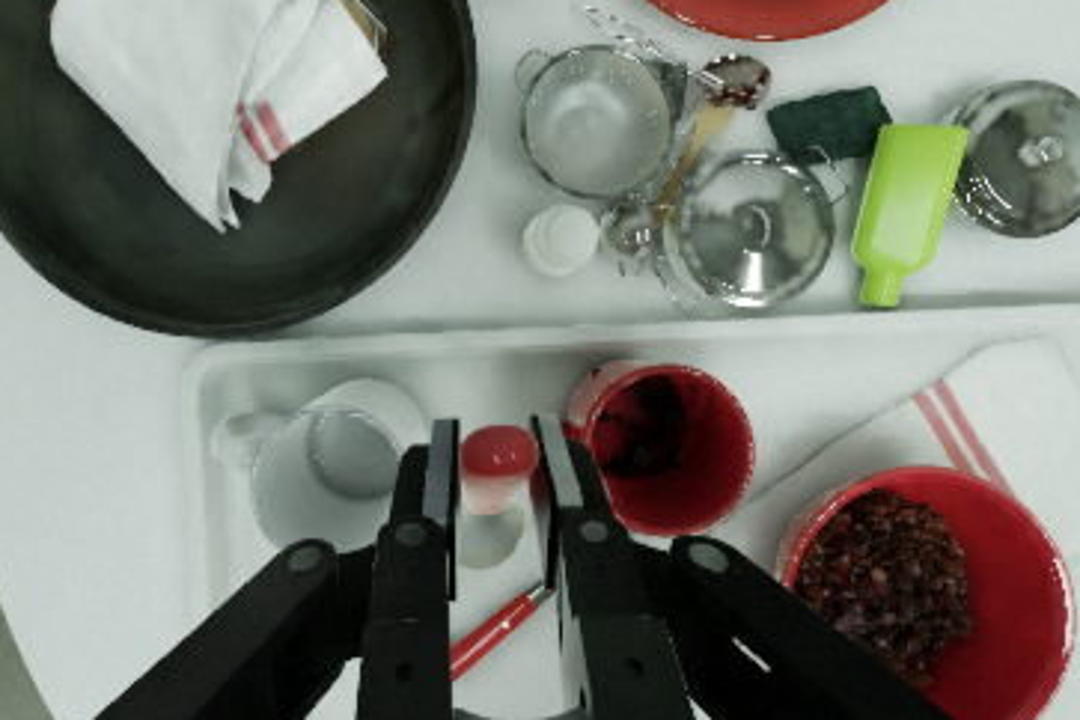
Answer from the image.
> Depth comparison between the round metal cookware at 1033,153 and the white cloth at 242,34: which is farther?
round metal cookware
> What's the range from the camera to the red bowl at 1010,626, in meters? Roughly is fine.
0.34
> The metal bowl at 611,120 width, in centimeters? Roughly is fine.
10
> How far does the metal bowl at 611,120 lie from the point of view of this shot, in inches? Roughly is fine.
15
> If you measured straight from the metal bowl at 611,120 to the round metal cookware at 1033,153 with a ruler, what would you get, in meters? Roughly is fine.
0.26
